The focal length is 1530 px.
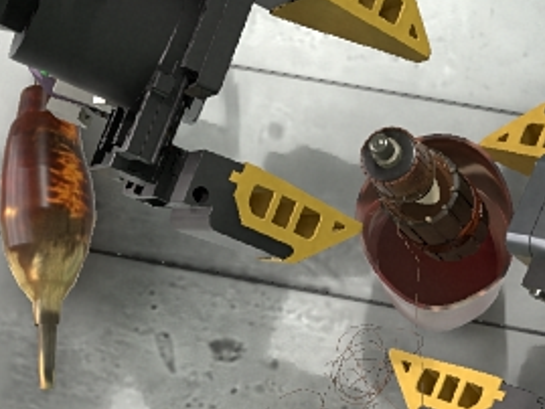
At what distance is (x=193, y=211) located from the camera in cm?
55.1

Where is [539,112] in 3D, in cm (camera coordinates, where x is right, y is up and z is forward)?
(11.4, 3.9, 65.3)

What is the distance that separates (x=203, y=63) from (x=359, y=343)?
0.193 meters

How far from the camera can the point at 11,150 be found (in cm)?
67.6

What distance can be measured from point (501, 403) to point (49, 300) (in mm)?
201

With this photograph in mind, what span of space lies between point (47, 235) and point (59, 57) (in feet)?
0.495

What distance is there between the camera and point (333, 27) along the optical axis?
0.580 metres

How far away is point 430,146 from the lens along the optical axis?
62.0cm

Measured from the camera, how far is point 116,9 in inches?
20.49

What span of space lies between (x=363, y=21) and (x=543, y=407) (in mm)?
165

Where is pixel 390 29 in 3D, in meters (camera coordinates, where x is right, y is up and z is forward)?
(0.043, 0.064, 0.563)

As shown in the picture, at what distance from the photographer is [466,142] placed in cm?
60.8

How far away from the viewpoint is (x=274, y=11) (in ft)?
1.931

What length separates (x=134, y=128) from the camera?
1.716ft

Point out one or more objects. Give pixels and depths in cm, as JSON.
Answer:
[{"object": "copper wound motor armature", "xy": [398, 171], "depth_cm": 56.4}]
